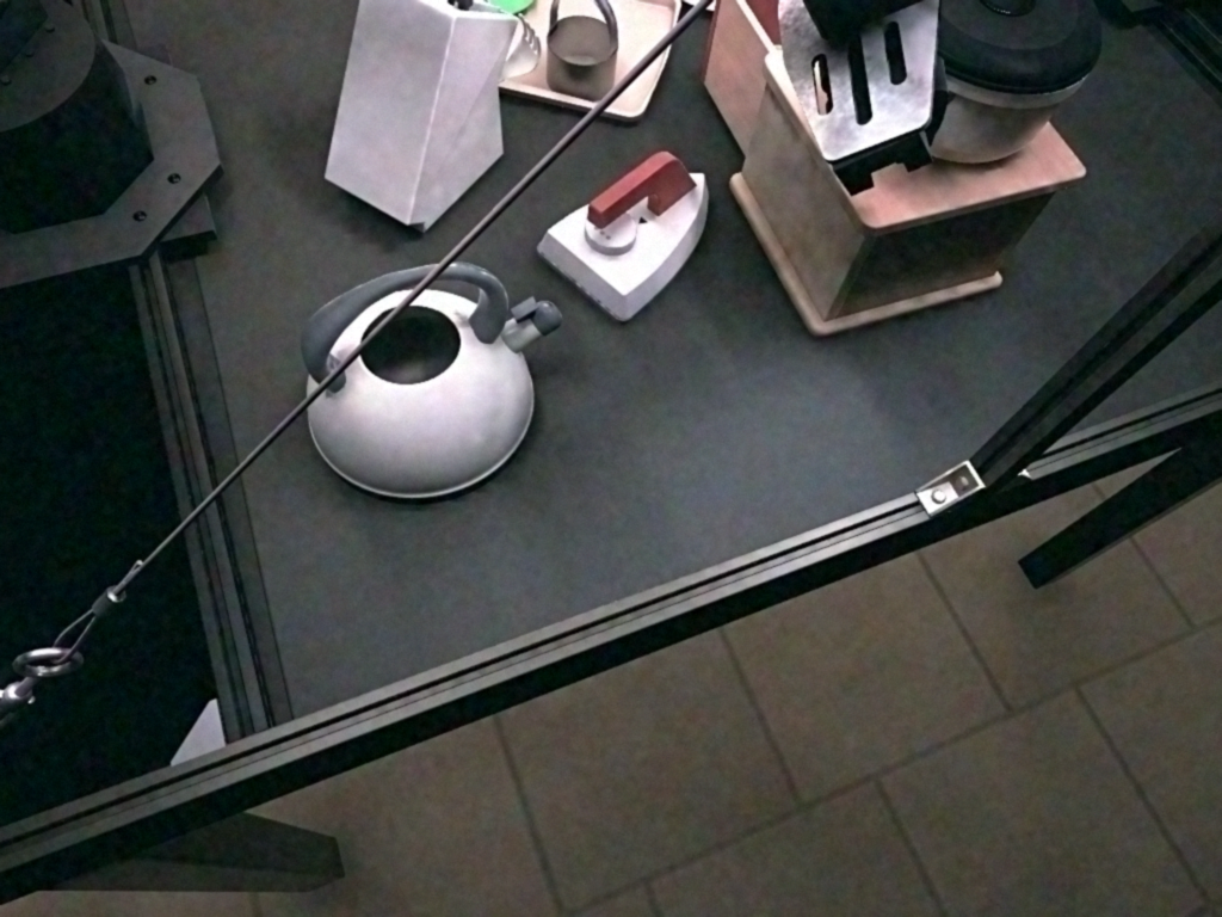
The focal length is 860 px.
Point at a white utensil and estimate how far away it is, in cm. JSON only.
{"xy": [518, 63], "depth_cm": 57.0}
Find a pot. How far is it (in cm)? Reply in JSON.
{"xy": [1004, 131], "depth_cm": 47.7}
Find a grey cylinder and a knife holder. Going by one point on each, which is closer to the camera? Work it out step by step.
Grey cylinder: pixel (567, 74), depth ≈ 63.5 cm
Knife holder: pixel (438, 63), depth ≈ 51.4 cm
Compare the depths: 51.4 < 63.5
Answer: knife holder
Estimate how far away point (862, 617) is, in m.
1.292
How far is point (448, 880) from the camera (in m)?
1.092
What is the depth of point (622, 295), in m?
0.552
